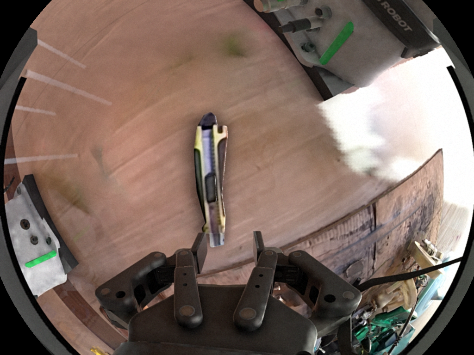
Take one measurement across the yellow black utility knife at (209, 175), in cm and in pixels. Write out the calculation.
Physical span ≈ 13.7 cm
Endpoints: (208, 233), (211, 112)
Apparent span = √((211 − 208)² + (233 − 112)²) = 121 px
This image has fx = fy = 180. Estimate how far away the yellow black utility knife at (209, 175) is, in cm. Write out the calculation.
Distance from the camera = focal length × physical span ÷ apparent span = 180 × 13.7 ÷ 121 = 20.4 cm
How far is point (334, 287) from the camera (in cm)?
6.7
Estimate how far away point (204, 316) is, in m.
0.06
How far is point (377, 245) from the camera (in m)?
0.23
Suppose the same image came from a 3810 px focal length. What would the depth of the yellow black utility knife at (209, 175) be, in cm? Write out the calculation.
Distance from the camera = focal length × physical span ÷ apparent span = 3810 × 13.7 ÷ 121 = 431.4 cm
